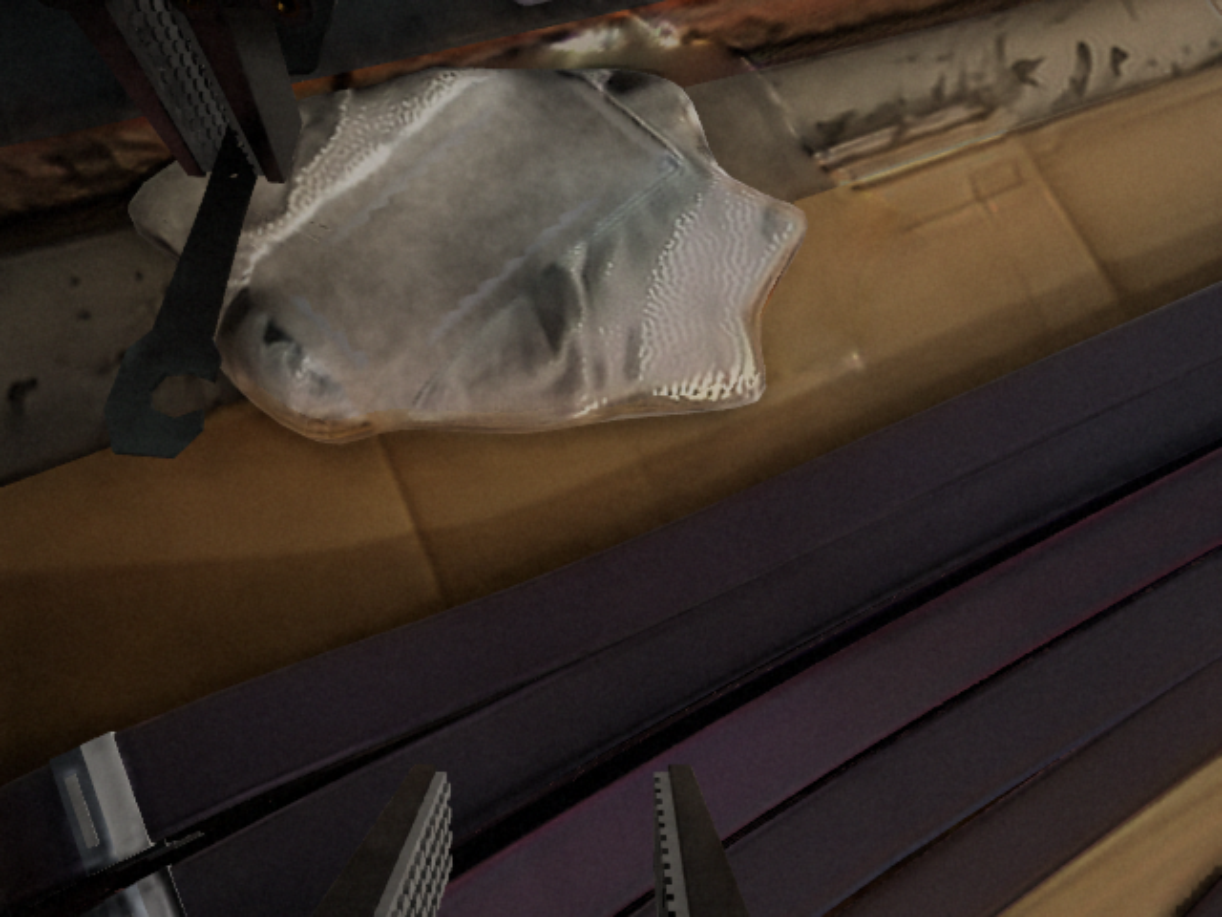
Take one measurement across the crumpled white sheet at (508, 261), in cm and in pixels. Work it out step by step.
Physical size ~ 16.4 cm
Edges: (497, 69), (519, 433)
Size in pixels = sqrt((519 - 497)**2 + (433 - 69)**2) = 365 px
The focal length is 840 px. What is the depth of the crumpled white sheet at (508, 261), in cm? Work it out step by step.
Distance = focal length * physical size / size in pixels = 840 * 16.4 / 365 = 37.7 cm
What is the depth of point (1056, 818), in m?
0.35
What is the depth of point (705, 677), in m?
0.32
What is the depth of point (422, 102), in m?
0.36
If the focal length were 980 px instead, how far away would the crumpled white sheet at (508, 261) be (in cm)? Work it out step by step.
Distance = focal length * physical size / size in pixels = 980 * 16.4 / 365 = 44.0 cm
